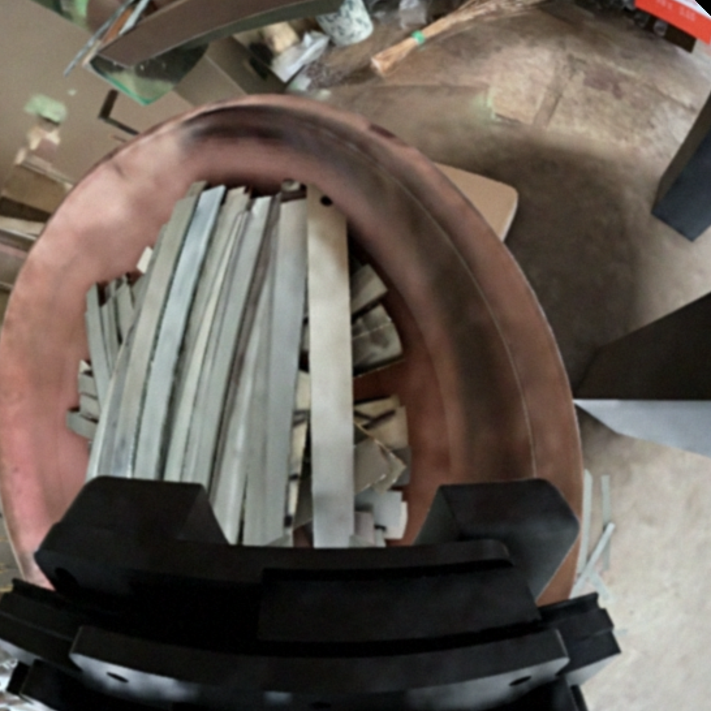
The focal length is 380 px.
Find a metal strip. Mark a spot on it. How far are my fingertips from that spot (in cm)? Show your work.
Where the fingertips would meet: at (320, 542), depth ≈ 15.3 cm
Metal strip: at (323, 350), depth ≈ 17.6 cm
Ahead = object depth - fingertip depth = 17.6 - 15.3 = 2.3 cm
Right of the fingertips ≈ 0.1 cm
Down from the fingertips ≈ -8.4 cm
Straight-line distance = √(ahead² + right² + down²) = √(2.3² + 0.1² + (-8.4)²) = 8.7 cm
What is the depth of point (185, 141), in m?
0.197
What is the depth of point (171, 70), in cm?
38.5
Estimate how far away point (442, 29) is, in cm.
75.9
